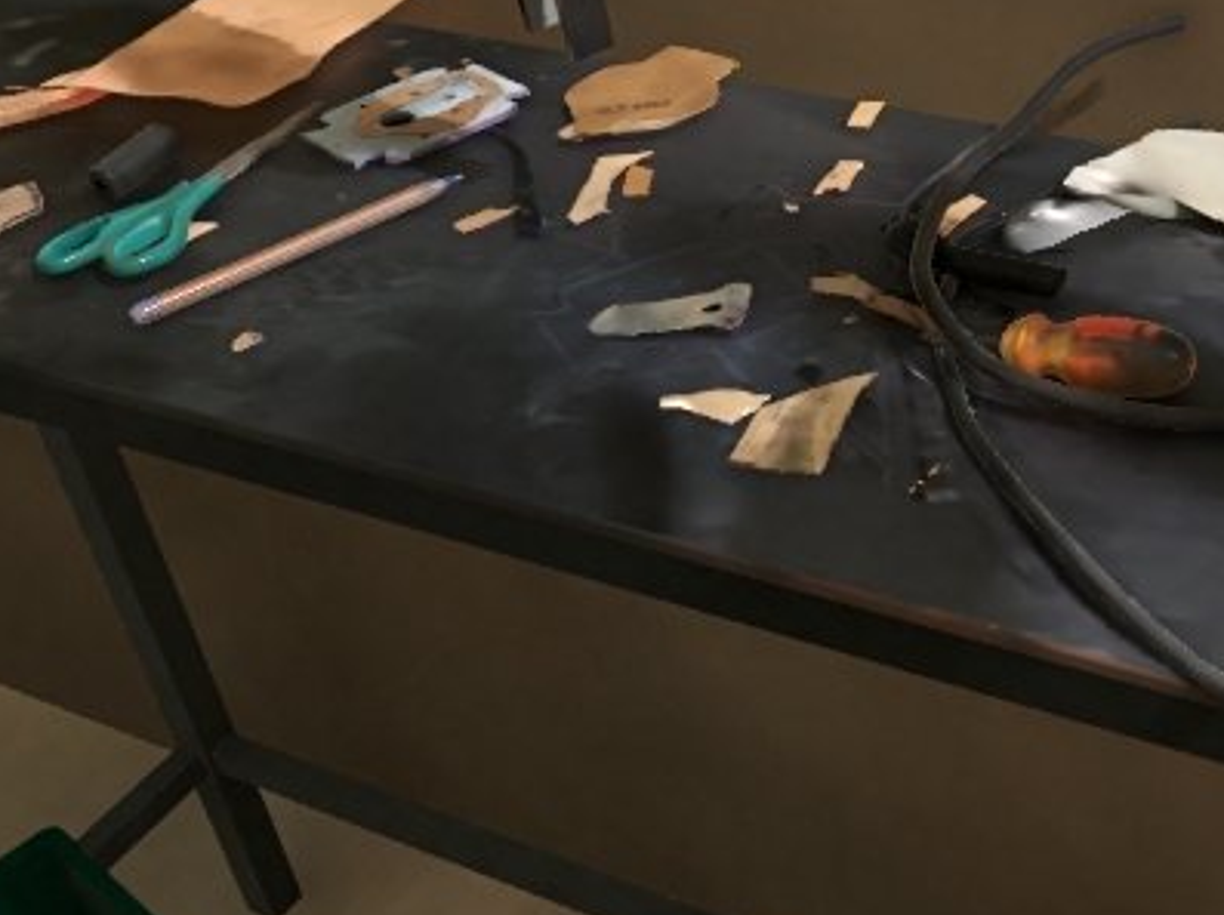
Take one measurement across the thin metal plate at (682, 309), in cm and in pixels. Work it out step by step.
Actual span ~ 6.4 cm
Edge pixels: (595, 315), (748, 303)
Apparent span = sqrt((748 - 595)**2 + (315 - 303)**2) = 153 px
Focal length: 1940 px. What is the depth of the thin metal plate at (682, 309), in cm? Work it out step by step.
Depth = focal length * actual span / apparent span = 1940 * 6.4 / 153 = 81.2 cm
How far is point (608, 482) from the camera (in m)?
0.70
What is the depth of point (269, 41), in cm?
101.2
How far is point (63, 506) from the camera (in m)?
1.72
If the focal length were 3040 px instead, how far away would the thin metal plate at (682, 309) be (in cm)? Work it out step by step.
Depth = focal length * actual span / apparent span = 3040 * 6.4 / 153 = 127.2 cm
